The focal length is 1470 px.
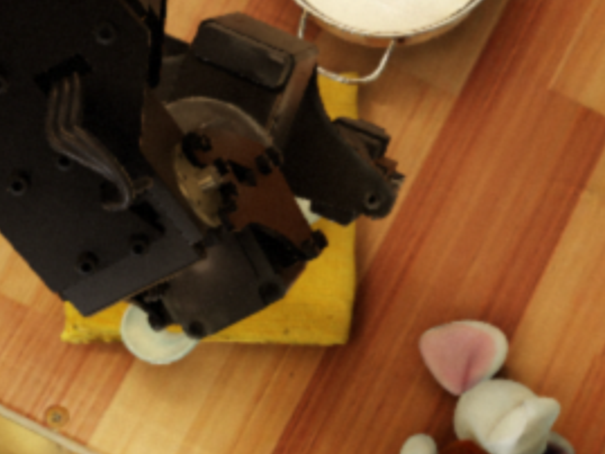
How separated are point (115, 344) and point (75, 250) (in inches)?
8.76

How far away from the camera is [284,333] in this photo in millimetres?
524

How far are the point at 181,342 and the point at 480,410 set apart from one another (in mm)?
107

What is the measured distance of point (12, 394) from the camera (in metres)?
0.53

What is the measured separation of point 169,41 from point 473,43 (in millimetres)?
152

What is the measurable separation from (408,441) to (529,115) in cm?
13.6

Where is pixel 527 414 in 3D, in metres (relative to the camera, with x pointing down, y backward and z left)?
(0.062, -0.482, -0.074)

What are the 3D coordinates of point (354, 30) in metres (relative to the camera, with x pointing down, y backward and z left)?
(-0.071, -0.534, -0.019)

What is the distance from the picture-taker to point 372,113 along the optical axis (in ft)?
1.83

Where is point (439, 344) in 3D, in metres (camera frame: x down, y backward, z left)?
(0.042, -0.519, -0.048)

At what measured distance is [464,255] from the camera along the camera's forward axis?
1.780ft

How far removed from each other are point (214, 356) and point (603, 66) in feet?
0.61

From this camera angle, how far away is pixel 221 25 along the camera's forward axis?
0.40 m

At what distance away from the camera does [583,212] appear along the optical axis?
1.792 ft

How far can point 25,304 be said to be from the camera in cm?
54.0

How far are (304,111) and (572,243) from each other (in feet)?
0.51

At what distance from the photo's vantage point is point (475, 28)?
1.856 ft

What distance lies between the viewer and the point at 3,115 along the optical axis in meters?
0.30
